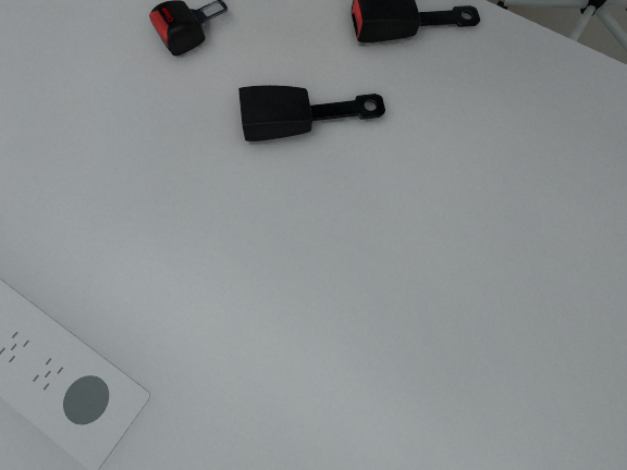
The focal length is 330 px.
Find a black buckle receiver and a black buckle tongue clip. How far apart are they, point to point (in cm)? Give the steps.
Black buckle receiver: at (271, 108), depth ≈ 33.7 cm
Black buckle tongue clip: at (186, 26), depth ≈ 37.0 cm
Difference across the image ≈ 14.3 cm
Depth difference = 37.0 − 33.7 = 3.3 cm
Straight-line distance = √(difference across the image² + depth difference²) = √(14.3² + 3.3²) = 14.7 cm
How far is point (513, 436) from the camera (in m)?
0.286
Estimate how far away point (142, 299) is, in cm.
31.4
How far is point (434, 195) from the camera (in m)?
0.347
